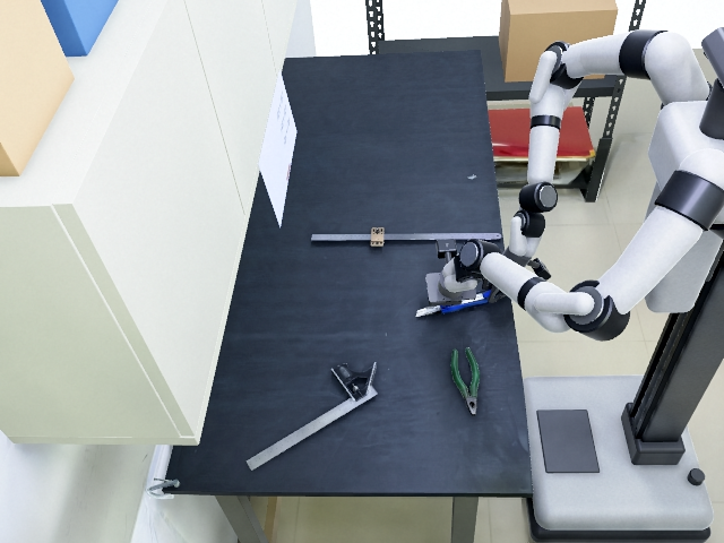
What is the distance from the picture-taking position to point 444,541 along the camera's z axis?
206.9 centimetres

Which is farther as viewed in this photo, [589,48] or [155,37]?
[589,48]

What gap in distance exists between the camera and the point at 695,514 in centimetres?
187.0

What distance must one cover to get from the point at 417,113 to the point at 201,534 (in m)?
1.313

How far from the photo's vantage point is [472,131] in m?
2.029

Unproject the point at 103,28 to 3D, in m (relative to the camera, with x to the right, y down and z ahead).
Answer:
(-0.284, -0.267, 0.772)

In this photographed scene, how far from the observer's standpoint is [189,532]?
1.646m

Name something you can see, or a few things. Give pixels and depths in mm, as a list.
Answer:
- combination square (287, 442): 1411 mm
- green handled pliers (468, 402): 1431 mm

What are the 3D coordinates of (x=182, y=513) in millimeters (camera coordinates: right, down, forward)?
(-408, 550, 1597)

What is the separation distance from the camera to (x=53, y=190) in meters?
0.594

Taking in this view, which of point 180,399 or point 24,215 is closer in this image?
point 24,215

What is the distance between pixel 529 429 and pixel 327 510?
666 millimetres

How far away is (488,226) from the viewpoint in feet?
5.816

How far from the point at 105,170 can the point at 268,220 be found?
120.9 cm

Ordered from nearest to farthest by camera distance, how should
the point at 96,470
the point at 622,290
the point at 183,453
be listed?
the point at 622,290 < the point at 96,470 < the point at 183,453

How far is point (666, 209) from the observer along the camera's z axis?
105.9 cm

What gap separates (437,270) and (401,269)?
0.087 meters

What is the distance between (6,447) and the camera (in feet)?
2.960
